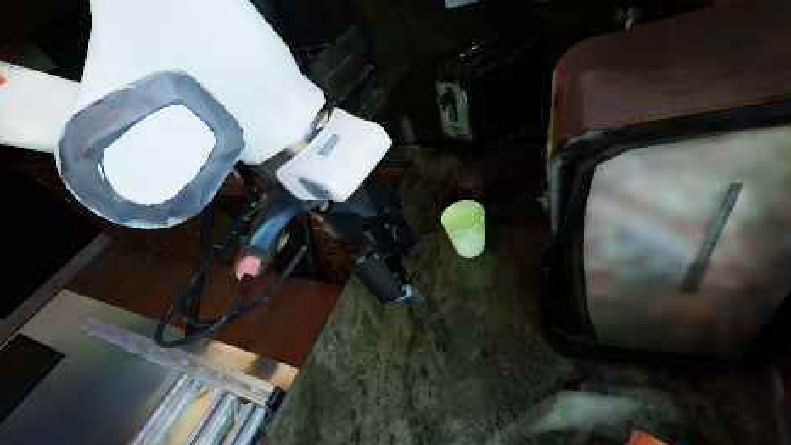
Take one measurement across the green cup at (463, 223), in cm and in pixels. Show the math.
Physical size ≈ 10.1 cm
Opposite edges: (463, 200), (463, 256)
Apparent size = 256 - 200 = 56 px
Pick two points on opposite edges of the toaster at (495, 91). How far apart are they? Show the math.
Physical size ≈ 24.0 cm
Opposite edges: (473, 45), (519, 138)
Apparent size = √((519 - 473)² + (138 - 45)²) = 104 px
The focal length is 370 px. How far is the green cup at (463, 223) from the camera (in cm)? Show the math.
Depth = focal length × physical size / apparent size = 370 × 10.1 / 56 = 66.7 cm
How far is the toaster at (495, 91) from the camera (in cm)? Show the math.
Depth = focal length × physical size / apparent size = 370 × 24.0 / 104 = 85.4 cm
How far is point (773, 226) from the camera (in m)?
0.28
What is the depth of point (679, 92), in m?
0.27
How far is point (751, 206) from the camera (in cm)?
27.5
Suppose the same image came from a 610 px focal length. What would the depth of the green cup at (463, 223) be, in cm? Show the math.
Depth = focal length × physical size / apparent size = 610 × 10.1 / 56 = 110.0 cm
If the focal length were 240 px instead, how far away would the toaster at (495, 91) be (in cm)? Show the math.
Depth = focal length × physical size / apparent size = 240 × 24.0 / 104 = 55.4 cm
